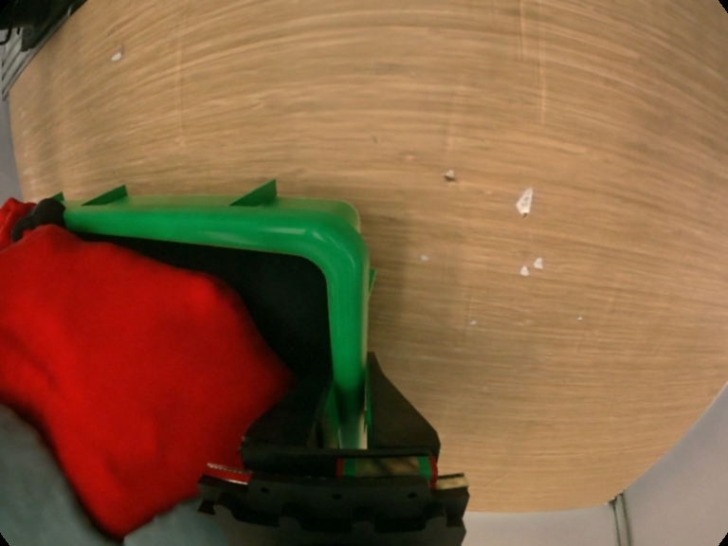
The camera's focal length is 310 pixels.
What's the range from the camera to the green bin located at (335,227)? Give it in cm. A rough figure will do. Spell it out.
Answer:
Nine centimetres
How much distance separates the camera from point (682,390)? Give it in cm. A rough figure will do. Spell it out.
Answer:
Eighteen centimetres
distance from camera to point (138,30)? Give it in cm. A rough figure will do. Spell it out.
Answer:
Fifteen centimetres
What's the camera depth reading for point (325,395)? Give it in cm. A rough figure will do. Spell it out.
Answer:
Eleven centimetres
Straight-line distance, point (541,508) to the green bin located at (335,227)? Give it in cm. A rough figure will do. Spell it out.
Answer:
Fifty-five centimetres
